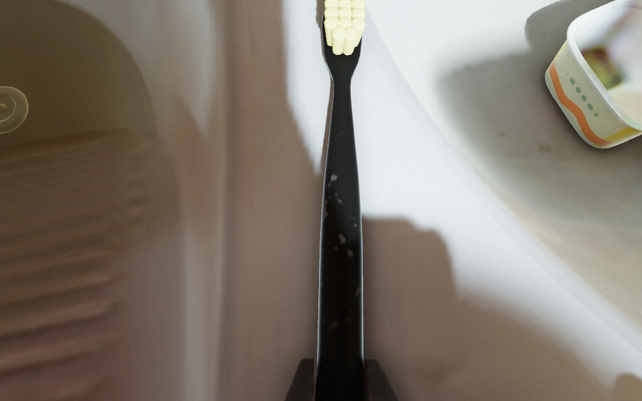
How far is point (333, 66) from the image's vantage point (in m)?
0.12

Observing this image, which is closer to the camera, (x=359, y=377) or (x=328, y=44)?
(x=359, y=377)

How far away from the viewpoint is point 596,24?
34.3 centimetres

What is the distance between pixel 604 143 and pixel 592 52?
101 millimetres

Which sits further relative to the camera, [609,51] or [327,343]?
[609,51]

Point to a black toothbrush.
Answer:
(344, 335)

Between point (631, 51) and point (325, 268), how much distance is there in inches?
16.34

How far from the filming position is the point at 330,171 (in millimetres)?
113

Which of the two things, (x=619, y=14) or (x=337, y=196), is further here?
(x=619, y=14)

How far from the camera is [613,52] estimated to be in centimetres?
37.5

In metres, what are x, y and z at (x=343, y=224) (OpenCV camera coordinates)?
(0.006, 0.007, 0.107)

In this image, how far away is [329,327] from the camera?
101 mm

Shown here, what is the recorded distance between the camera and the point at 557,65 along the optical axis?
0.35m

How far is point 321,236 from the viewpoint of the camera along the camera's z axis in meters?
0.11

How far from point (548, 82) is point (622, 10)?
0.251ft

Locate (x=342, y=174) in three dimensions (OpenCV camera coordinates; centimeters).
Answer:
(0.6, -0.7, 11.2)

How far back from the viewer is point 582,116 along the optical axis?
13.77 inches
